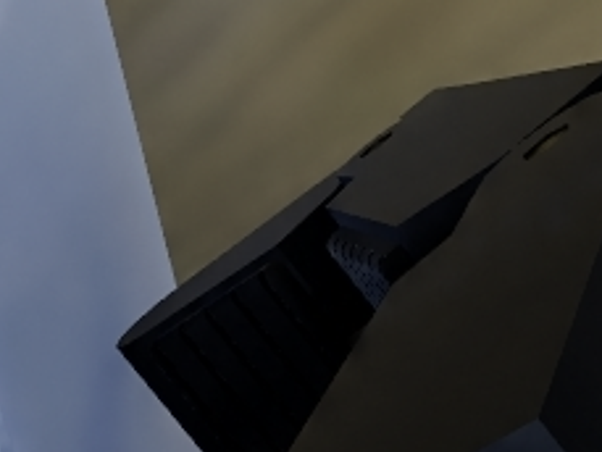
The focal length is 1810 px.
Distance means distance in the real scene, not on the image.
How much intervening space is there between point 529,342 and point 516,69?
0.683 feet

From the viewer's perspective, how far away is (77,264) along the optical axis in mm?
176

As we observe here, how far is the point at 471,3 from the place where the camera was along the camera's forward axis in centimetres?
28.5

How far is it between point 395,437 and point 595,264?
0.01 meters

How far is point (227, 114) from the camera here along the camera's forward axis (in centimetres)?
30.4

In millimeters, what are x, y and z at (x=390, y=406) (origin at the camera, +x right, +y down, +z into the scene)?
(5, 9, 94)

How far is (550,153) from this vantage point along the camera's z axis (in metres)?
0.12

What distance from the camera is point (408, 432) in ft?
0.29

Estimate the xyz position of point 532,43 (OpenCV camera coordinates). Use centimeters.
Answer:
(3.6, -2.9, 28.8)

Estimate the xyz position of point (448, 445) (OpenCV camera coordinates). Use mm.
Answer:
(7, 10, 82)

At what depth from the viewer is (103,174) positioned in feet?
0.61

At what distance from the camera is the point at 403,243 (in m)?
0.14

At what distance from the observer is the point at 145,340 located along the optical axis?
17.9 cm

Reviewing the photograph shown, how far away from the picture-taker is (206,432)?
18.2 cm
